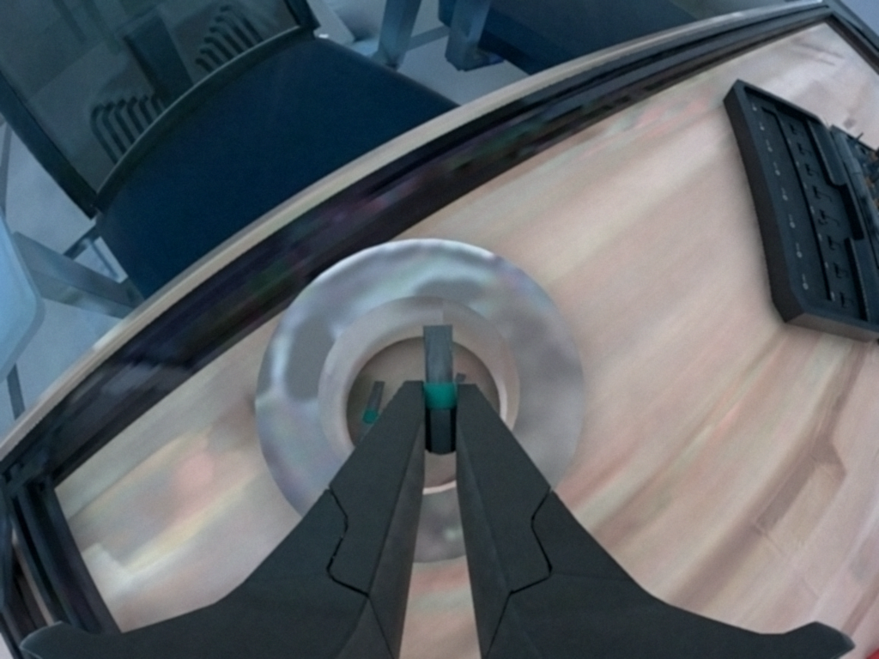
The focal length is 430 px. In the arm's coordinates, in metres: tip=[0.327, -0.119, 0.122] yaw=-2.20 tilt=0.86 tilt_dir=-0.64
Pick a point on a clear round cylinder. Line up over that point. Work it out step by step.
Clear round cylinder: at (478, 289)
Spot straight below the gripper: (439, 428)
Error right in the image ≈ 0.012 m
Error up in the image ≈ 0.037 m
Image right, in the arm's axes = (cos(yaw), sin(yaw)) = (cos(-2.20), sin(-2.20)) = (-0.589, -0.808)
Image up, in the arm's axes = (-sin(yaw), cos(yaw)) = (0.808, -0.589)
Move = error right * image right + error up * image up = 0.012 * (-0.589, -0.808) + 0.037 * (0.808, -0.589) = (0.023, -0.031) m
Goal = tip + move = (0.327, -0.119) + (0.023, -0.031) = (0.350, -0.150) m
Distance to move = sqrt(0.023^2 + (-0.031)^2) = 0.039 m
Lined up before moving (within 0.02 m)? 0.039 >= 0.02, so no
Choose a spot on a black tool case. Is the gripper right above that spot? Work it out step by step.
Black tool case: at (801, 214)
Spot straight below the gripper: (439, 428)
Error right in the image ≈ 0.201 m
Error up in the image ≈ 0.102 m
Image right, in the arm's axes = (cos(yaw), sin(yaw)) = (cos(-2.20), sin(-2.20)) = (-0.589, -0.808)
Image up, in the arm's axes = (-sin(yaw), cos(yaw)) = (0.808, -0.589)
Move = error right * image right + error up * image up = 0.201 * (-0.589, -0.808) + 0.102 * (0.808, -0.589) = (-0.036, -0.222) m
Goal = tip + move = (0.327, -0.119) + (-0.036, -0.222) = (0.291, -0.341) m
Distance to move = sqrt((-0.036)^2 + (-0.222)^2) = 0.225 m
Lined up (within 0.02 m)? 0.225 >= 0.02, so no
